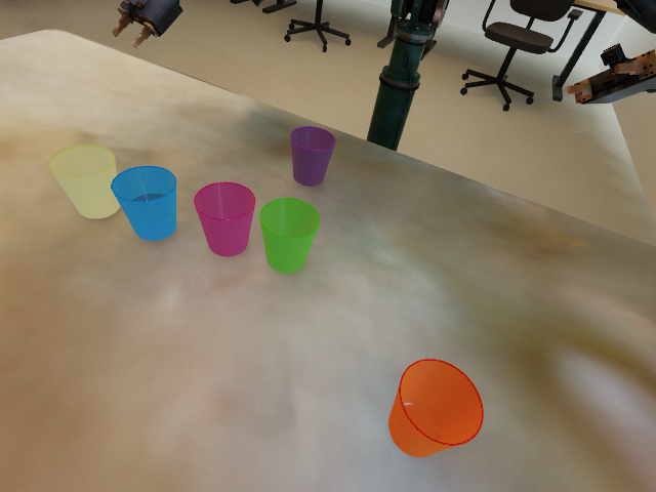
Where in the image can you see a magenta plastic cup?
[219,224]

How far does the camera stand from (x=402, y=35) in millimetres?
1158

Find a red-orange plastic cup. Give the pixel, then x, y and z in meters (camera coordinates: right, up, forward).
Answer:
[425,403], at (0.109, -0.175, 0.408)

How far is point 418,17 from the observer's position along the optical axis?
1.124 meters

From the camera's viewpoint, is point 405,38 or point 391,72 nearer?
point 405,38

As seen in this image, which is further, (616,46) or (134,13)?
(134,13)

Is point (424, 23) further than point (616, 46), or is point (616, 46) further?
point (424, 23)

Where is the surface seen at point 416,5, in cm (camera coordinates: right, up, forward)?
(26.4, 71.4, 109.2)

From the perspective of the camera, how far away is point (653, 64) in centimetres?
60.5

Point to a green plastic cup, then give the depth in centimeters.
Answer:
(284, 243), 46.2 centimeters

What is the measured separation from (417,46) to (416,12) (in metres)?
0.098

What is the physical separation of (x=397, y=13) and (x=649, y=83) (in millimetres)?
746

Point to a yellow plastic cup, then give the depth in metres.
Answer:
(85, 182), 0.484 metres

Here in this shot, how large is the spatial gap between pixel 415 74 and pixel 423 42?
0.097 m

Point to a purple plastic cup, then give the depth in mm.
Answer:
(311, 140), 671 mm

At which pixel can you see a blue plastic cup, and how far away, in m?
[155,194], 0.537 m

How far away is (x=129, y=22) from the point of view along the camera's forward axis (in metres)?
1.001

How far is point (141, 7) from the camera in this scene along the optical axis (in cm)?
95.3

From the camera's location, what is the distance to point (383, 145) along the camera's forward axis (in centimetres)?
141.2

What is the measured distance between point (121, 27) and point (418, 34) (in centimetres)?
85.3

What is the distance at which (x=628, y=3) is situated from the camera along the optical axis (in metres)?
0.863

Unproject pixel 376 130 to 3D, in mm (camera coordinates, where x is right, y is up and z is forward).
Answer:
(184, 435, 1388)

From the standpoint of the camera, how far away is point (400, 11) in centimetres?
113.2
